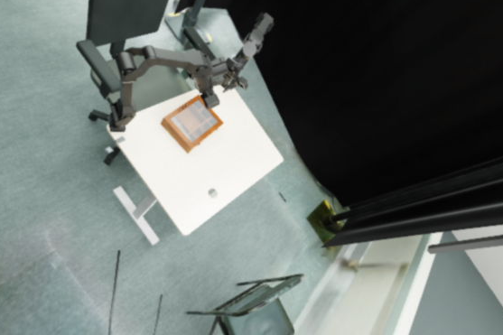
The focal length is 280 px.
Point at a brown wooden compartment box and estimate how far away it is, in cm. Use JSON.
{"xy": [182, 126], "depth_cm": 134.2}
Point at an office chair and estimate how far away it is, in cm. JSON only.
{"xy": [112, 3], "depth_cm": 121.4}
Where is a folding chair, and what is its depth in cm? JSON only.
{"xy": [257, 321], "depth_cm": 152.0}
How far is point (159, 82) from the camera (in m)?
1.607
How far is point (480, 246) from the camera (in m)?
1.799
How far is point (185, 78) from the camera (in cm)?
170.4
